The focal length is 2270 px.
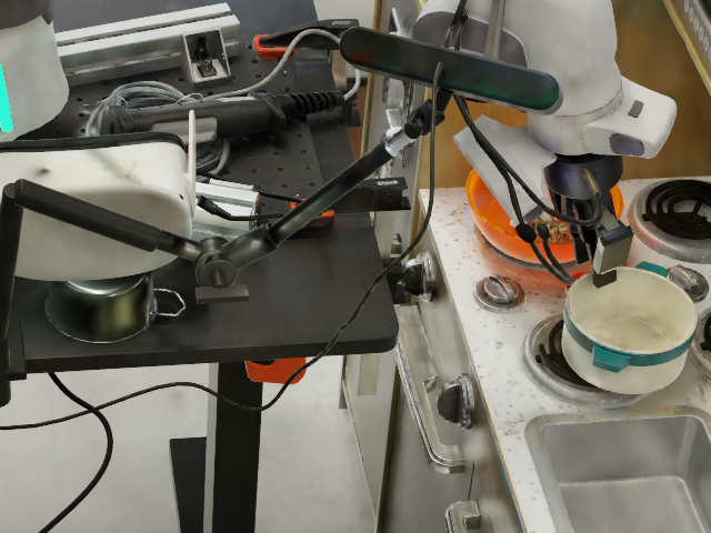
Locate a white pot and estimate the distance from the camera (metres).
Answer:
(649,347), 2.181 metres

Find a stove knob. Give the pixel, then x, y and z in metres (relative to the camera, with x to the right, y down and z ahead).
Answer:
(496,289), at (0.139, 0.023, 2.247)

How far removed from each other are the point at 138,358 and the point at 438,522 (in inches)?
23.51

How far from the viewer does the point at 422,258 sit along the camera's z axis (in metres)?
2.340

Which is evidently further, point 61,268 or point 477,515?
point 477,515

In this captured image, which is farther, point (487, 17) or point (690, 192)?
point (690, 192)

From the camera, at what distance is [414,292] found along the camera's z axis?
7.742ft

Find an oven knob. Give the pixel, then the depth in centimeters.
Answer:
(454, 391), 220.1 centimeters

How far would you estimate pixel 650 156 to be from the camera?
79.01 inches

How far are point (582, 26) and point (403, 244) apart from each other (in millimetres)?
586

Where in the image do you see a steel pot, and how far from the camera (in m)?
(74, 310), 1.892 m

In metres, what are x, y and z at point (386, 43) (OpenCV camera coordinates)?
(0.023, -0.170, 1.729)

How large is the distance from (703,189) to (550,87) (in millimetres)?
728

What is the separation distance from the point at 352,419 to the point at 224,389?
586mm

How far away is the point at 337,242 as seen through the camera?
6.674 ft

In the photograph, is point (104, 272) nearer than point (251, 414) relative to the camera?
Yes

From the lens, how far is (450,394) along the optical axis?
2.201m

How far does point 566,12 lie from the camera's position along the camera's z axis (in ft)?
6.324

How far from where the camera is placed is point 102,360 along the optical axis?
6.238ft

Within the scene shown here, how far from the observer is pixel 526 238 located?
186.2 centimetres

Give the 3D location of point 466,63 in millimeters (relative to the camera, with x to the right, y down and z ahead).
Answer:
(83, -153, 1714)
